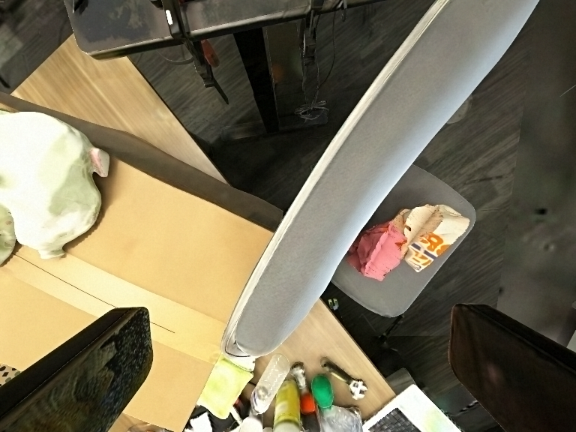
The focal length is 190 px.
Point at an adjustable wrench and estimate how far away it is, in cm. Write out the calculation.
Pixel: (357, 394)
Endpoints: (325, 357), (364, 395)
Size in the image = √((364 - 325)² + (395 - 357)²) = 54 px
Actual size ≈ 16.7 cm
Distance = focal length × actual size / size in the image = 190 × 16.7 / 54 = 58.8 cm
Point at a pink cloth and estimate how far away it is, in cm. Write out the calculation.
Pixel: (365, 256)
Endpoints: (357, 269), (398, 229)
Size in the image = √((398 - 357)² + (269 - 229)²) = 57 px
Actual size ≈ 17.5 cm
Distance = focal length × actual size / size in the image = 190 × 17.5 / 57 = 58.3 cm
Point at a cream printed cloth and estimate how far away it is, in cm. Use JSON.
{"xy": [437, 221], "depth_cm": 52.4}
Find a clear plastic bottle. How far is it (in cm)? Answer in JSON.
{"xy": [265, 392], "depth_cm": 50.6}
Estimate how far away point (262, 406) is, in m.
0.509
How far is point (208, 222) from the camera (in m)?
0.245
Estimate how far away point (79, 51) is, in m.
0.457
